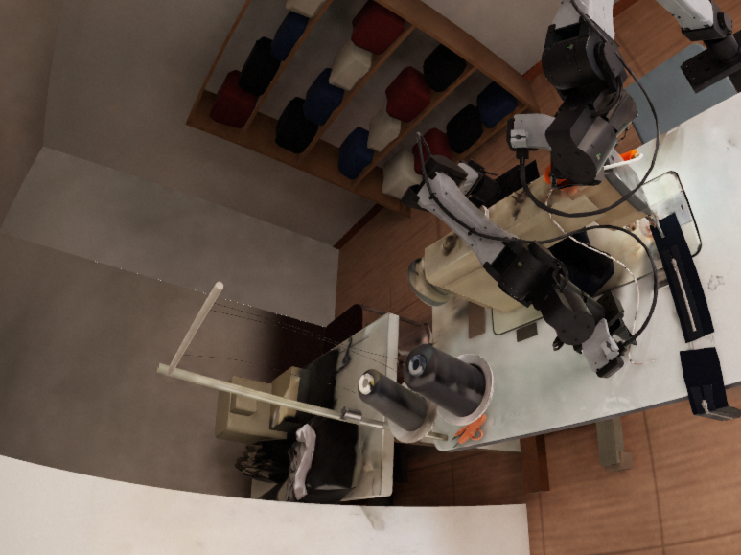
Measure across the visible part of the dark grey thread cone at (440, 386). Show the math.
Physical size ≈ 8.3 cm
Edges: (432, 402), (455, 357)
Size in pixels = √((455 - 432)² + (402 - 357)²) = 51 px
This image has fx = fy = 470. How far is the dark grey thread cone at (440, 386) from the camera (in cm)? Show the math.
Depth = focal length · physical size / size in pixels = 470 · 8.3 / 51 = 76.5 cm
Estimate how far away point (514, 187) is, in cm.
106.9
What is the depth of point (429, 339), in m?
2.273
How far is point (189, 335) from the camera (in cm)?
57.3
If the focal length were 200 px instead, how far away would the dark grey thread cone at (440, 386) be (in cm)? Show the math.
Depth = focal length · physical size / size in pixels = 200 · 8.3 / 51 = 32.5 cm
